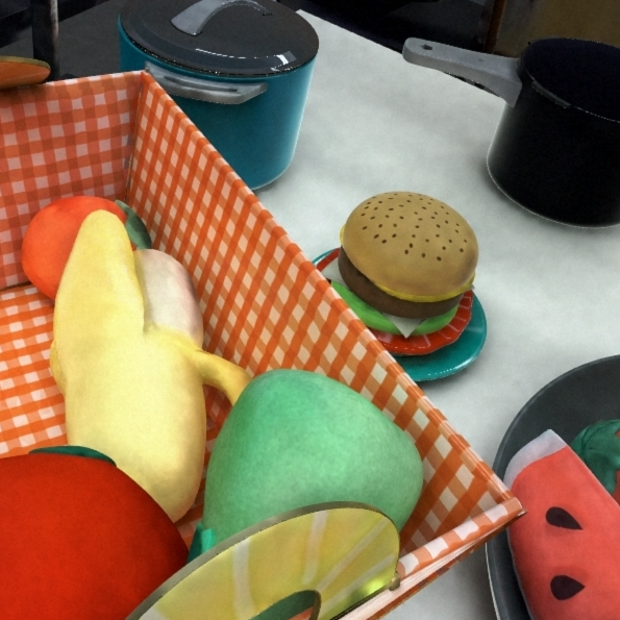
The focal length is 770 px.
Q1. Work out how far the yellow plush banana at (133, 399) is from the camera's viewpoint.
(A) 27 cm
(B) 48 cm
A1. A

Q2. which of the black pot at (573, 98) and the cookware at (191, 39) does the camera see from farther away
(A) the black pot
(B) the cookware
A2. A

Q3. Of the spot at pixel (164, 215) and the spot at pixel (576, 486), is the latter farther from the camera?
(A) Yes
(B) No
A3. B

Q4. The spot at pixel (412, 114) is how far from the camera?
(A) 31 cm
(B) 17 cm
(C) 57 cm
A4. C

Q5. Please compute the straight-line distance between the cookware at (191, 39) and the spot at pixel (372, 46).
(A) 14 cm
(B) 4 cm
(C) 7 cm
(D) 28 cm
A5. D

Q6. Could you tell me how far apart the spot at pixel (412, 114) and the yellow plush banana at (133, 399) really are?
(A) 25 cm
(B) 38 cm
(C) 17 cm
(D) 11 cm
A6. B

